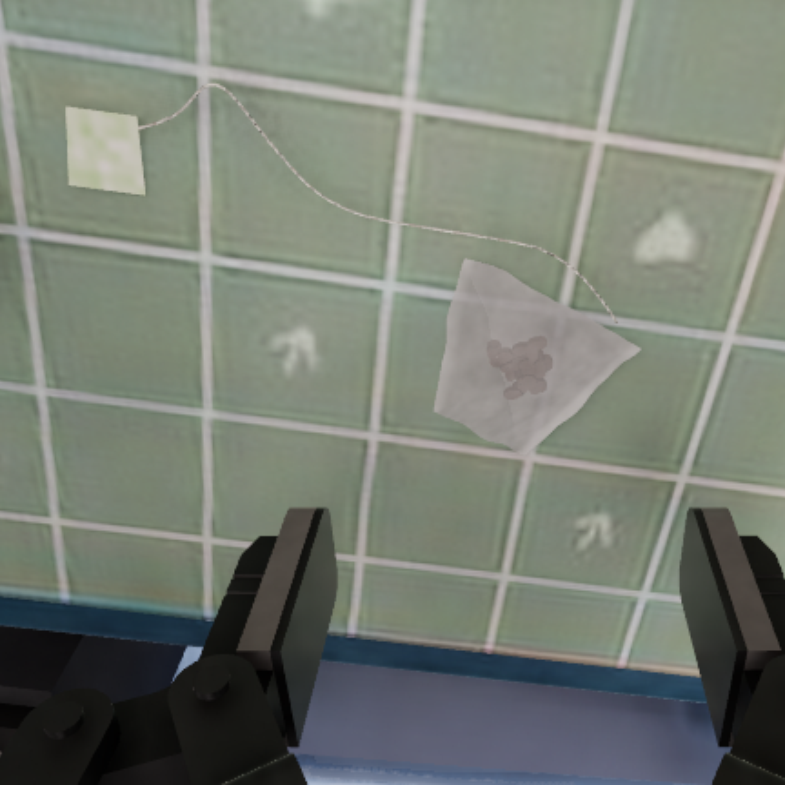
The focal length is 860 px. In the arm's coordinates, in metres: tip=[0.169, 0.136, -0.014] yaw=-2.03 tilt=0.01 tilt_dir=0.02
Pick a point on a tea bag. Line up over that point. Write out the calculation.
Tea bag: pixel (495, 349)
Going straight down, the gripper lands at: (509, 353)
Offset right in the picture ≈ -0.003 m
Offset up in the picture ≈ 0.002 m
Picture right, in the arm's axes = (cos(yaw), sin(yaw)) = (cos(-2.03), sin(-2.03)) = (-0.443, -0.896)
Picture up, in the arm's axes = (-sin(yaw), cos(yaw)) = (0.896, -0.443)
Move = offset right * picture right + offset up * picture up = -0.003 * (-0.443, -0.896) + 0.002 * (0.896, -0.443) = (0.003, 0.002) m
New position = tip + move = (0.169, 0.136) + (0.003, 0.002) = (0.172, 0.138) m
Length of the move = sqrt(0.003^2 + 0.002^2) = 0.004 m
Already lined up (within 0.02 m)? 0.004 < 0.02, so yes
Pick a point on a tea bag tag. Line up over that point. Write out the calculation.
Tea bag tag: pixel (100, 148)
Going straight down, the gripper lands at: (509, 353)
Offset right in the picture ≈ -0.104 m
Offset up in the picture ≈ 0.051 m
Picture right, in the arm's axes = (cos(yaw), sin(yaw)) = (cos(-2.03), sin(-2.03)) = (-0.443, -0.896)
Picture up, in the arm's axes = (-sin(yaw), cos(yaw)) = (0.896, -0.443)
Move = offset right * picture right + offset up * picture up = -0.104 * (-0.443, -0.896) + 0.051 * (0.896, -0.443) = (0.092, 0.071) m
New position = tip + move = (0.169, 0.136) + (0.092, 0.071) = (0.261, 0.207) m
Length of the move = sqrt(0.092^2 + 0.071^2) = 0.116 m
Already lined up (within 0.02 m)? 0.116 >= 0.02, so no
